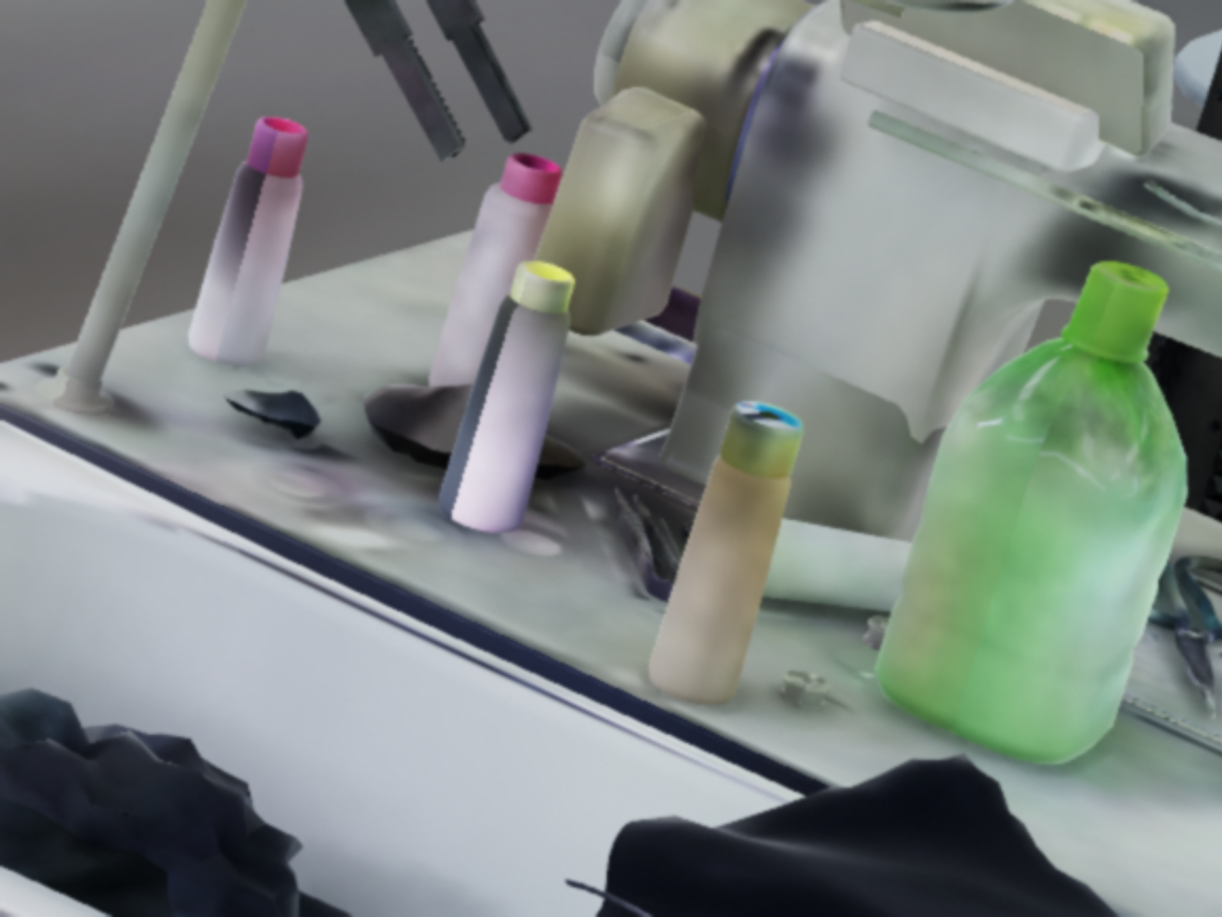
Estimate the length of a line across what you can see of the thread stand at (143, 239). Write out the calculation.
Real span ≈ 17.8 cm
Endpoints: (67, 411), (231, 43)
Span in pixels = √((231 − 67)² + (411 − 43)²) = 403 px
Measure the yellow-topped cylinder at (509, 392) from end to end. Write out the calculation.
Real span ≈ 11.7 cm
Endpoints: (476, 528), (542, 263)
Span in pixels = √((542 − 476)² + (528 − 263)²) = 273 px
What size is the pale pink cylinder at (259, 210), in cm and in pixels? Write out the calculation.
Real span ≈ 11.2 cm
Endpoints: (222, 362), (282, 119)
Span in pixels = √((282 − 222)² + (362 − 119)²) = 250 px
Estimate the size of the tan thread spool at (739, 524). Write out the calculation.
Real span ≈ 12.6 cm
Endpoints: (685, 700), (776, 406)
Span in pixels = √((776 − 685)² + (700 − 406)²) = 308 px
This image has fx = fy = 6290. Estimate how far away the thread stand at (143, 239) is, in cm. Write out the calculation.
Distance = focal length × real span ÷ span in pixels = 6290 × 17.8 ÷ 403 = 277.8 cm
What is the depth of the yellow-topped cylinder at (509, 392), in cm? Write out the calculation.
Distance = focal length × real span ÷ span in pixels = 6290 × 11.7 ÷ 273 = 269.6 cm
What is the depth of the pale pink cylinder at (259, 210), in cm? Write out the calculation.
Distance = focal length × real span ÷ span in pixels = 6290 × 11.2 ÷ 250 = 281.8 cm
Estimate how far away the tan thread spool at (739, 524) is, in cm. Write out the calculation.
Distance = focal length × real span ÷ span in pixels = 6290 × 12.6 ÷ 308 = 257.3 cm
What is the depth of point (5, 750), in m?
2.476
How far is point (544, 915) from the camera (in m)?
2.562
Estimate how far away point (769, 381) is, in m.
2.821
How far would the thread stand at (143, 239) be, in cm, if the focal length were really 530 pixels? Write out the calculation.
Distance = focal length × real span ÷ span in pixels = 530 × 17.8 ÷ 403 = 23.4 cm
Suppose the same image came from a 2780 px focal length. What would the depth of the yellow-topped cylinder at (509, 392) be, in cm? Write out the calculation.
Distance = focal length × real span ÷ span in pixels = 2780 × 11.7 ÷ 273 = 119.1 cm
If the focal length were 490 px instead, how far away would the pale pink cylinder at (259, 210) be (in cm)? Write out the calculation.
Distance = focal length × real span ÷ span in pixels = 490 × 11.2 ÷ 250 = 22.0 cm
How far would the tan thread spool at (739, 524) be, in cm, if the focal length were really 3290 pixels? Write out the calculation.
Distance = focal length × real span ÷ span in pixels = 3290 × 12.6 ÷ 308 = 134.6 cm
